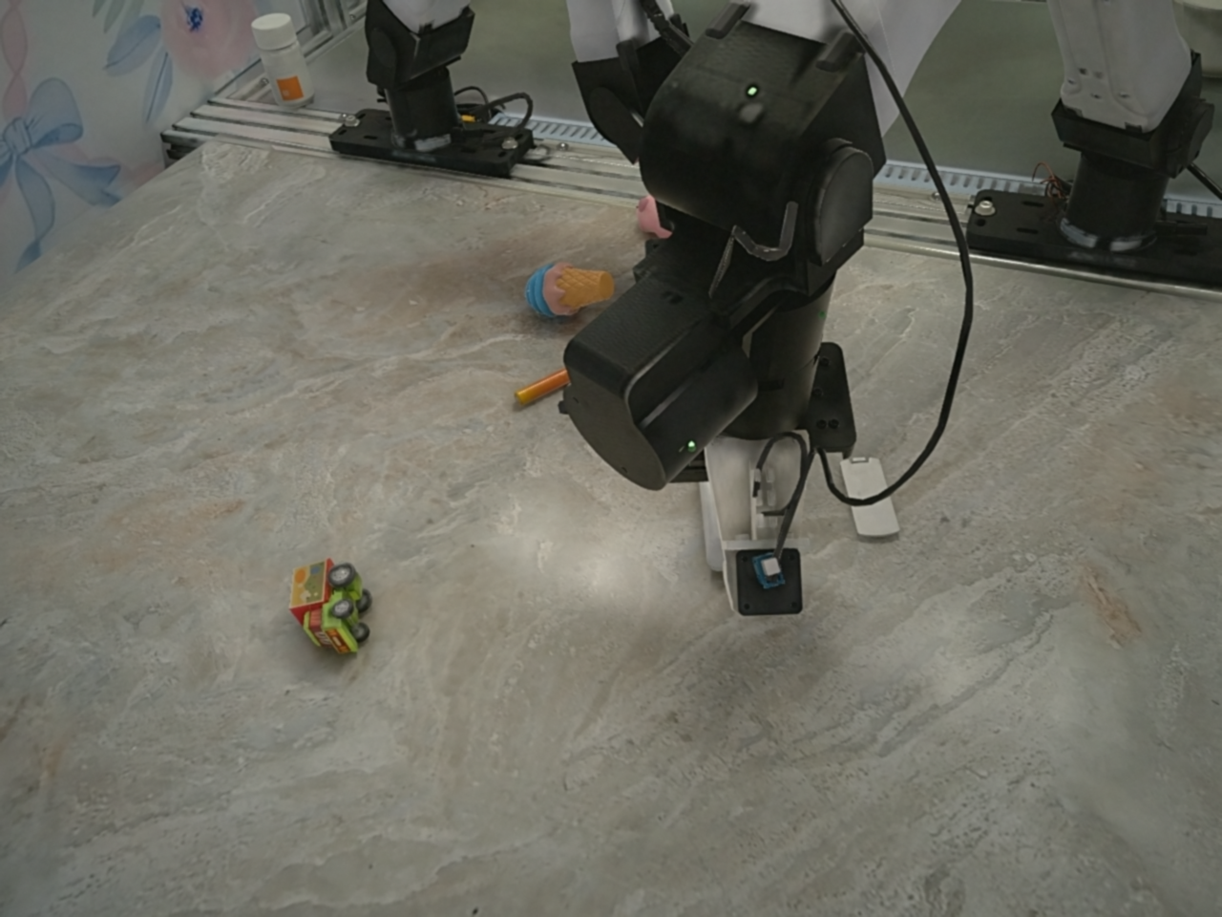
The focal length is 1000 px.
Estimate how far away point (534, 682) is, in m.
0.539
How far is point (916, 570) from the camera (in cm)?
57.2
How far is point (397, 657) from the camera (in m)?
0.558
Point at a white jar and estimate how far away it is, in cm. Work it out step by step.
Position in the image: (287, 83)
Edge pixels: (279, 48), (298, 106)
Apparent size = √((298 − 279)² + (106 − 48)²) = 61 px
True size ≈ 6.1 cm
Distance = focal length × true size / apparent size = 1000 × 6.1 / 61 = 100.0 cm
